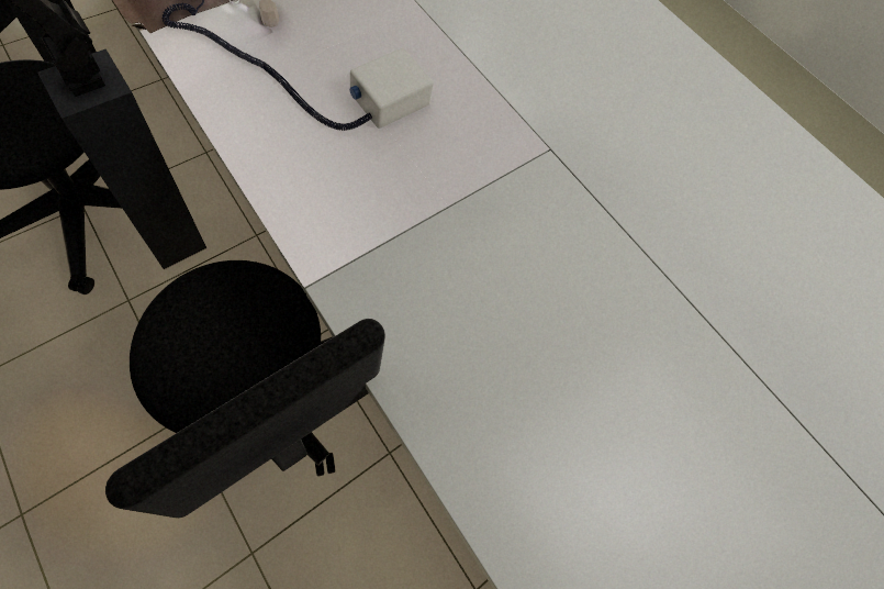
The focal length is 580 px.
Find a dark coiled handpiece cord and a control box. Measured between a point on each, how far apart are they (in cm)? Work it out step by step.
Dark coiled handpiece cord: at (259, 62), depth ~ 128.1 cm
Control box: at (393, 88), depth ~ 121.3 cm
Difference in the image plane ~ 30.8 cm
Depth difference = 128.1 - 121.3 = 6.8 cm
Distance = sqrt(difference in the image plane**2 + depth difference**2) = sqrt(30.8**2 + 6.8**2) = 31.5 cm
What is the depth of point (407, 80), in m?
1.23
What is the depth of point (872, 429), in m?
1.06
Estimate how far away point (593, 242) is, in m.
1.18
